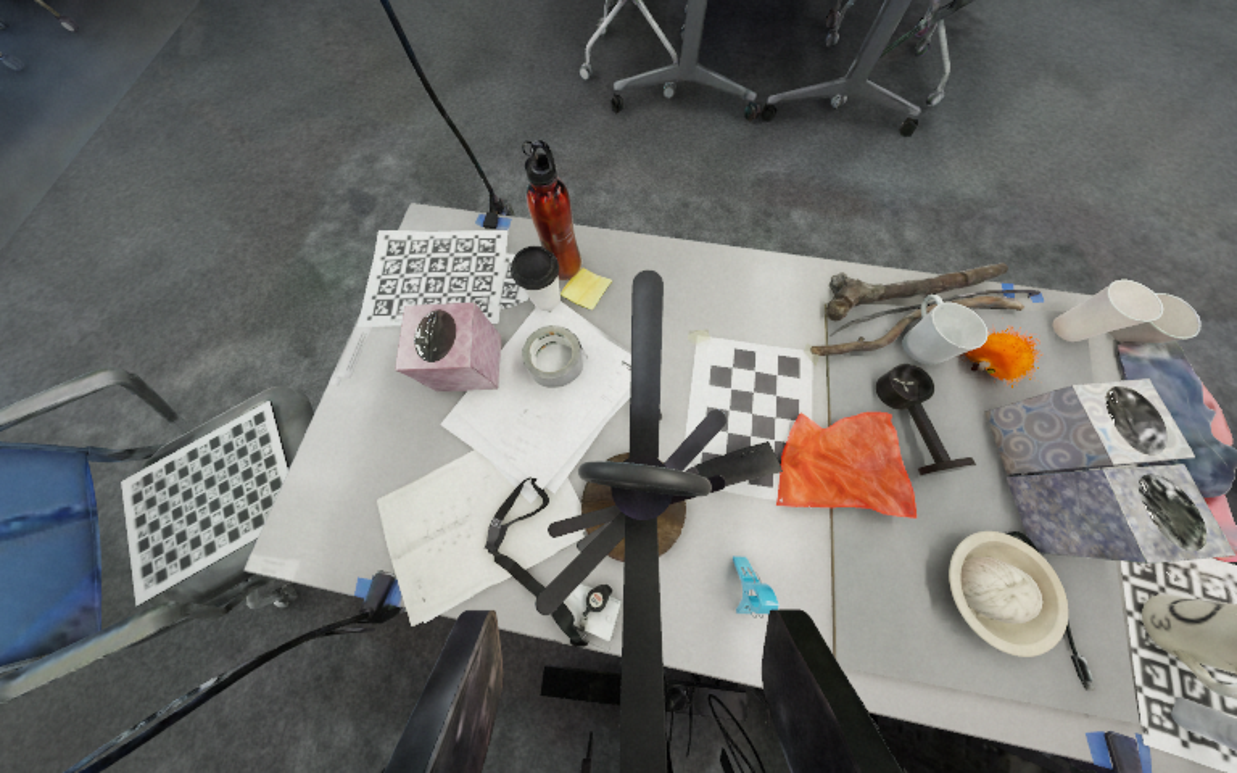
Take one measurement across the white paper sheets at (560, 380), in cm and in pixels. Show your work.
Physical size: about 28.2 cm
Edges: (498, 449), (603, 333)
Size in pixels = sqrt((603 - 498)^2 + (449 - 333)^2) = 156 px
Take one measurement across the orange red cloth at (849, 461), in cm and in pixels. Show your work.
Physical size: about 15.4 cm
Edges: (846, 506), (854, 415)
Size in pixels = sqrt((854 - 846)^2 + (506 - 415)^2) = 91 px
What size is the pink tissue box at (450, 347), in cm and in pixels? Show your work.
Physical size: about 16.5 cm
Edges: (398, 347), (500, 347)
Size in pixels = 500 - 398 = 102 px
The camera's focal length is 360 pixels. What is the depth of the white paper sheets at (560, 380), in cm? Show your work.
Distance = focal length * physical size / size in pixels = 360 * 28.2 / 156 = 65.1 cm
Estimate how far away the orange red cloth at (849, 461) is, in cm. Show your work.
Distance = focal length * physical size / size in pixels = 360 * 15.4 / 91 = 60.9 cm
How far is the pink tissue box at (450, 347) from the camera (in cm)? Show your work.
Distance = focal length * physical size / size in pixels = 360 * 16.5 / 102 = 58.2 cm
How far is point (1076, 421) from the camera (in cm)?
50.3
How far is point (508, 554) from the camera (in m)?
0.57
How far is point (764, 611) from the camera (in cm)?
45.1
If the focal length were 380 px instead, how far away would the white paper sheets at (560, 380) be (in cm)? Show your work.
Distance = focal length * physical size / size in pixels = 380 * 28.2 / 156 = 68.7 cm
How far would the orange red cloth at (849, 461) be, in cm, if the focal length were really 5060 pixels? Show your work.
Distance = focal length * physical size / size in pixels = 5060 * 15.4 / 91 = 856.3 cm
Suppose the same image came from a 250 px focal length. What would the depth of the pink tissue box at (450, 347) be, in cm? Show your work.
Distance = focal length * physical size / size in pixels = 250 * 16.5 / 102 = 40.4 cm
